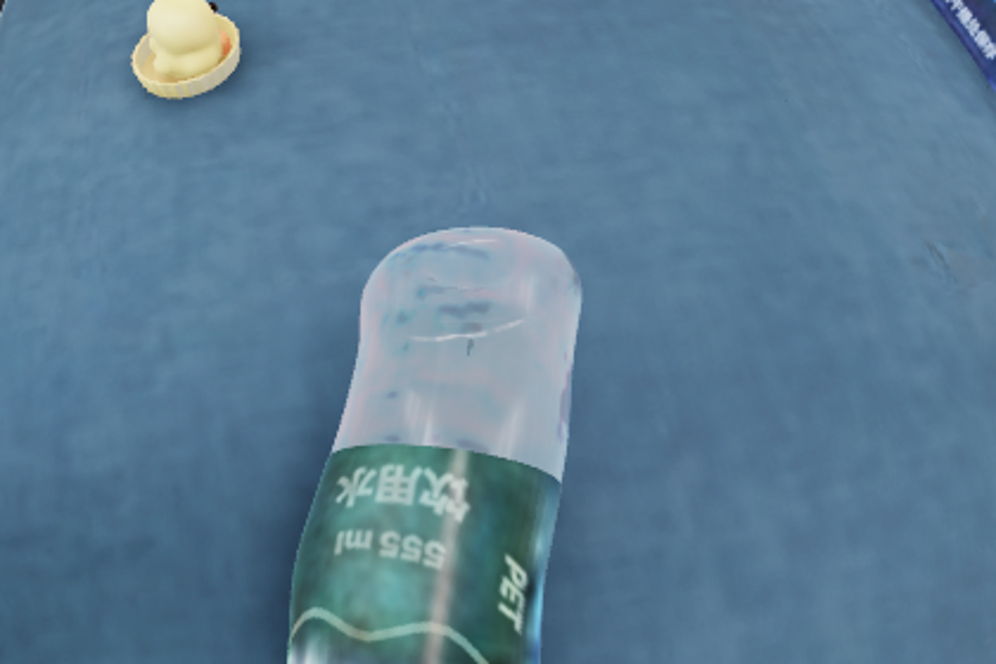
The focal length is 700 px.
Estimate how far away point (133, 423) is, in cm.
22.0
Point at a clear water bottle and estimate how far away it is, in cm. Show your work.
Location: (473, 454)
Edges: (289, 611), (540, 642)
Size in pixels = sqrt((540 - 289)^2 + (642 - 611)^2) = 253 px
True size: about 5.9 cm
Depth = focal length * true size / size in pixels = 700 * 5.9 / 253 = 16.3 cm
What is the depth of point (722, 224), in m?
0.247
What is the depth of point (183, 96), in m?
0.265
